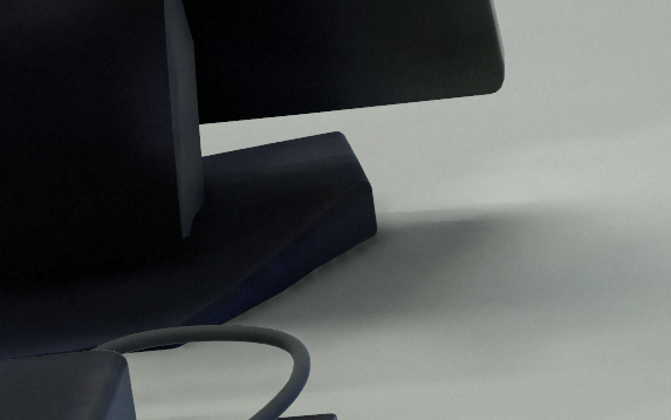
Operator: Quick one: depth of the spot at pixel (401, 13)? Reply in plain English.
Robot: Maybe 134 centimetres.
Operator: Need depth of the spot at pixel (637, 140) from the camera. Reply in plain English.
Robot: The camera is 144 centimetres from the spot at pixel (637, 140).
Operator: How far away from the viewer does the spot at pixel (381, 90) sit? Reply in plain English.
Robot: Its depth is about 137 centimetres.
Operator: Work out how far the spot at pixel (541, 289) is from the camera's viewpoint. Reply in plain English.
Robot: The depth is 128 centimetres.
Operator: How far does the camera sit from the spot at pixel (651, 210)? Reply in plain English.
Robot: Maybe 135 centimetres.
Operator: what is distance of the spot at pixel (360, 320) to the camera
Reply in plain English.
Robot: Around 127 centimetres.
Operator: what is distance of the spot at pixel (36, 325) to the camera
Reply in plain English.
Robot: 131 centimetres or so.
